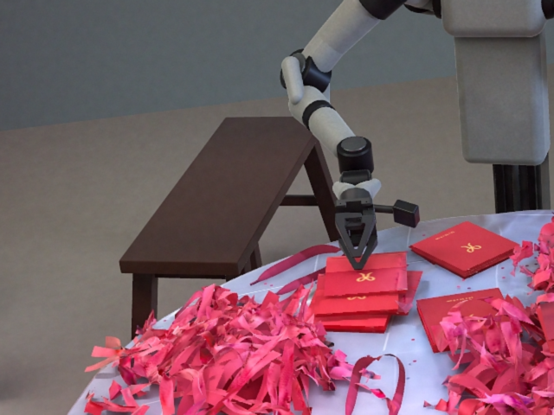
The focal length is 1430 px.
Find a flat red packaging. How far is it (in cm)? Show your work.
Position in the image: (391, 270)
Opposite edges: (325, 278), (406, 272)
Apparent span = sqrt((406 - 325)**2 + (278 - 272)**2) = 81 px
Real span ~ 13.8 cm
Distance from the camera = focal length * real span / apparent span = 1430 * 13.8 / 81 = 243.6 cm
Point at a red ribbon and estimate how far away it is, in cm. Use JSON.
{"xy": [264, 277], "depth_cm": 253.7}
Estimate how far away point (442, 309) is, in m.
2.33
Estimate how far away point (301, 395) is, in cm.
213.8
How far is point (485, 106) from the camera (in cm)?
282.9
